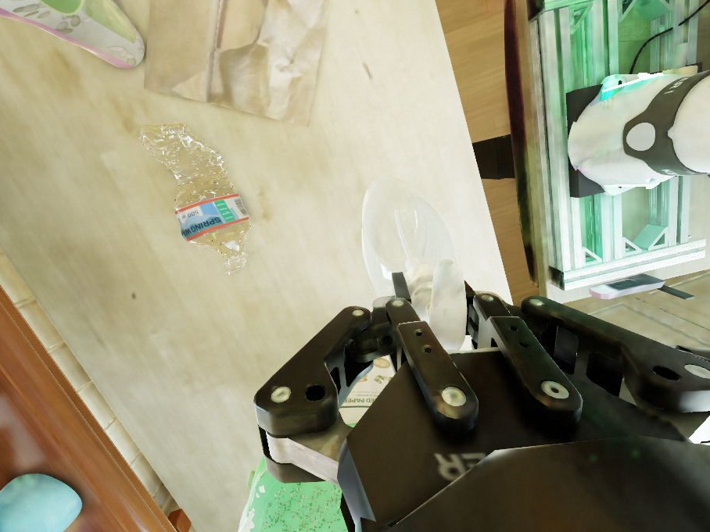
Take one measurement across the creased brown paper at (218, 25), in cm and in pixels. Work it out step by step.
True size ≈ 20.2 cm
Opposite edges: (149, 9), (321, 49)
Size in pixels = sqrt((321 - 149)^2 + (49 - 9)^2) = 177 px
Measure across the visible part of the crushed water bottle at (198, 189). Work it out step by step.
True size ≈ 18.3 cm
Opposite edges: (168, 123), (236, 270)
Size in pixels = sqrt((236 - 168)^2 + (270 - 123)^2) = 162 px
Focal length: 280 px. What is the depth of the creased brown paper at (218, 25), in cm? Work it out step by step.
Depth = focal length * true size / size in pixels = 280 * 20.2 / 177 = 32.0 cm
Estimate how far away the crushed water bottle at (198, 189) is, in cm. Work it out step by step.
Depth = focal length * true size / size in pixels = 280 * 18.3 / 162 = 31.6 cm
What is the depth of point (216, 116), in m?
0.360
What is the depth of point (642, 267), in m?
0.531
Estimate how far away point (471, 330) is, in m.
0.132
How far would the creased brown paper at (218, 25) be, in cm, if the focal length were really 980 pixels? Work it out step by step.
Depth = focal length * true size / size in pixels = 980 * 20.2 / 177 = 111.8 cm
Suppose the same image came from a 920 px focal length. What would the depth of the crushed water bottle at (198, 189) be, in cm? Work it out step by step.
Depth = focal length * true size / size in pixels = 920 * 18.3 / 162 = 103.9 cm
